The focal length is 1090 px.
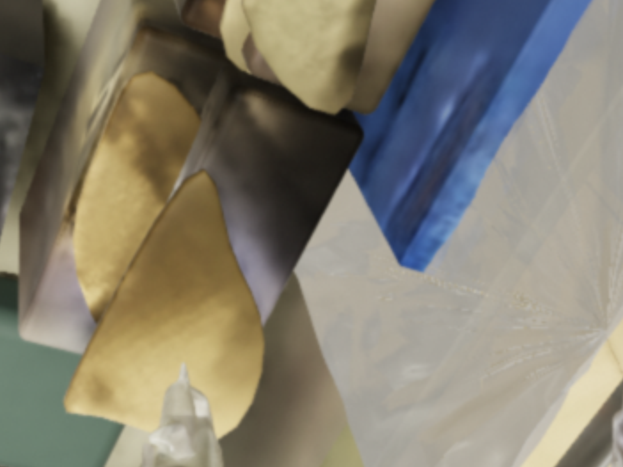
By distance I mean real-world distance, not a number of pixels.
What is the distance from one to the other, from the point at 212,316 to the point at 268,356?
0.09m

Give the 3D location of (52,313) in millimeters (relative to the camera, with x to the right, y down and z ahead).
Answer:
(-95, 29, 393)

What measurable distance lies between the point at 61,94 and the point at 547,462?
0.53m

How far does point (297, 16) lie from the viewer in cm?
32.1

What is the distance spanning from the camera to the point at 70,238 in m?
0.38

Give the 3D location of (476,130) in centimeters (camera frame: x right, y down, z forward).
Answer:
(4.5, -2.8, 31.1)

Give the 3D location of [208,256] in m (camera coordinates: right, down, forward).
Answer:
(-0.034, 0.008, 0.356)

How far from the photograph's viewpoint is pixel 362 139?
360mm

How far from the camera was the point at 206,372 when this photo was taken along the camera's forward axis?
381mm

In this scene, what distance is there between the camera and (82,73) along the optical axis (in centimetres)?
41.9

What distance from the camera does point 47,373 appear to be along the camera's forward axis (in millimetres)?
470

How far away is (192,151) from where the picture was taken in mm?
359

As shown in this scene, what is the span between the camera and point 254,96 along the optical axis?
0.34m

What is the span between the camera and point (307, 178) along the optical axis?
0.36 metres

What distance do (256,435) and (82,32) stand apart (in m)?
0.18

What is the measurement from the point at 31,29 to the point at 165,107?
66mm
